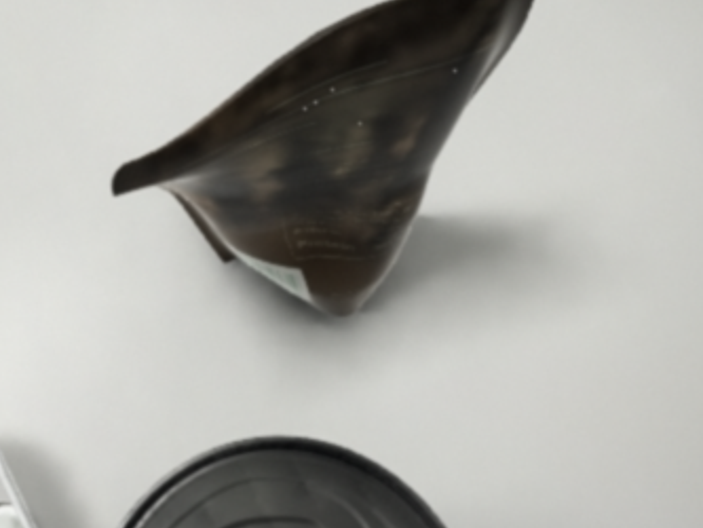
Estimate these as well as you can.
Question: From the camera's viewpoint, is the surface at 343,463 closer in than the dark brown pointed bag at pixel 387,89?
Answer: Yes.

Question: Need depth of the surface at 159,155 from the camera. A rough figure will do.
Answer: 24cm.

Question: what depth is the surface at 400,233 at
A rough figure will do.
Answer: 37cm.

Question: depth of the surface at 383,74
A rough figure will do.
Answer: 26cm.

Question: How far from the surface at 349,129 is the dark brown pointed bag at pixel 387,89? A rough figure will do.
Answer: 2cm.

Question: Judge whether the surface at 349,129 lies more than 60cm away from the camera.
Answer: No.

